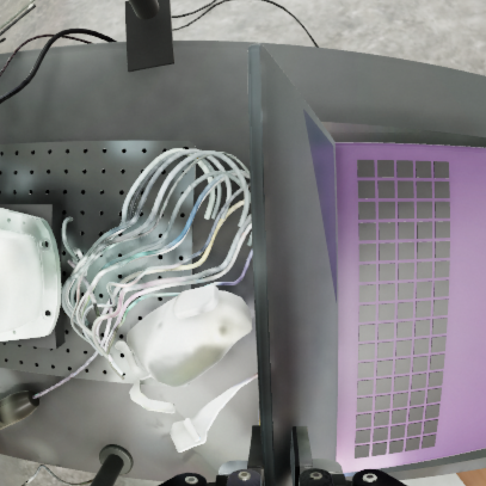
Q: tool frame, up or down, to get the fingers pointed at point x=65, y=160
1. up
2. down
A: 1
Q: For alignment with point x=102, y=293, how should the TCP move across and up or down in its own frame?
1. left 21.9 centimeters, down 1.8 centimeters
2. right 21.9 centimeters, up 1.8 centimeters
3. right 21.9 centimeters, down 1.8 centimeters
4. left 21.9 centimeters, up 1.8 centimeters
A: 4
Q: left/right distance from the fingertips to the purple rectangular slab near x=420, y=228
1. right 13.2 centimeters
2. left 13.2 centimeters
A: 1
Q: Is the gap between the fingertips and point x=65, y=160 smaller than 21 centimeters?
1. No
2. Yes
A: 1
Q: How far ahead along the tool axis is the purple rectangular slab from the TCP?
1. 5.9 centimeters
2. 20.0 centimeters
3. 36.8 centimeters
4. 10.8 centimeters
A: 2
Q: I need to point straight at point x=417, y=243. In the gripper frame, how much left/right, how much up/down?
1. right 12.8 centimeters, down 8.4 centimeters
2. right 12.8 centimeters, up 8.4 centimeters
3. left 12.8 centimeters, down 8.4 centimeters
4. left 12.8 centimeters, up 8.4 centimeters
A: 2
